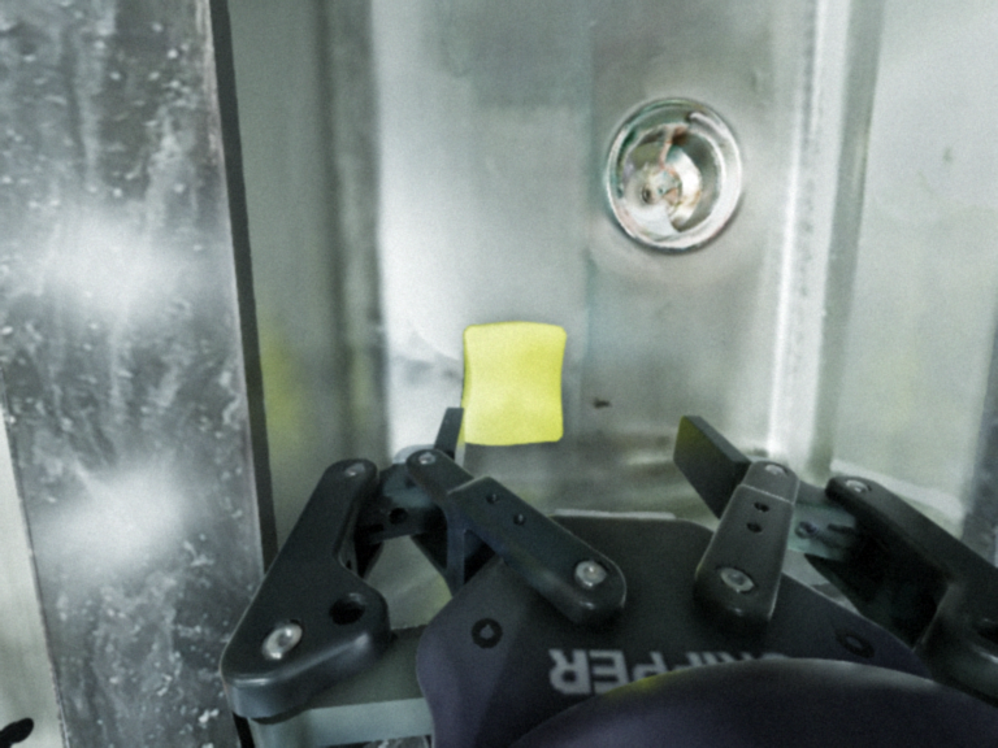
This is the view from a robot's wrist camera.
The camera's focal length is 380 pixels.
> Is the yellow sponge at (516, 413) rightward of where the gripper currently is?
No.
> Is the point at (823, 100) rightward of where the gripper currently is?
Yes.
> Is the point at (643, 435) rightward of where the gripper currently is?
Yes.
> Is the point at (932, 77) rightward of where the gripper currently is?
Yes.
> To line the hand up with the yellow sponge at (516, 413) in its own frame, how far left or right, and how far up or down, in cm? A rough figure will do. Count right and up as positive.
-2, -5
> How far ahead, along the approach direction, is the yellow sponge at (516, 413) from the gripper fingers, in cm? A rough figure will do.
11
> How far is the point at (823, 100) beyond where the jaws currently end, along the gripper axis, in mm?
196
